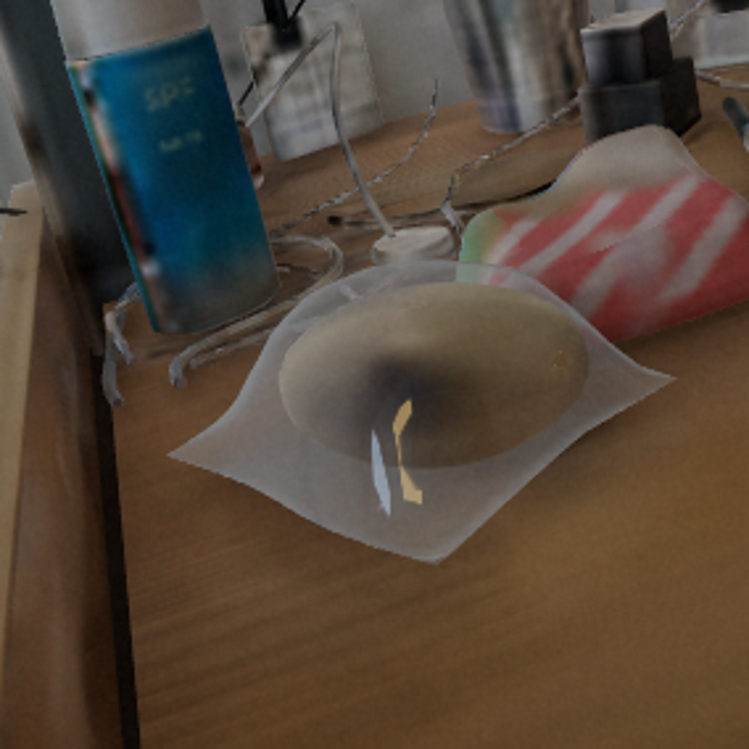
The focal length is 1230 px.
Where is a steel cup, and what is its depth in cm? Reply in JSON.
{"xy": [518, 46], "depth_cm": 57.0}
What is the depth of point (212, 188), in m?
0.405
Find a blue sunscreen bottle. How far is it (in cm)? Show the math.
Position in the image: (170, 220)
Edges: (138, 47), (214, 326)
Size in pixels = sqrt((214 - 138)^2 + (326 - 47)^2) = 289 px
True size: about 9.4 cm
Distance = focal length * true size / size in pixels = 1230 * 9.4 / 289 = 40.0 cm
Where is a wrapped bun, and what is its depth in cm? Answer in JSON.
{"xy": [412, 373], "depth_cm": 25.7}
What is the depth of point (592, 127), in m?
0.523
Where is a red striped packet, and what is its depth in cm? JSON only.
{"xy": [623, 212], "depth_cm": 35.8}
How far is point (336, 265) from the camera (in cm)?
42.9
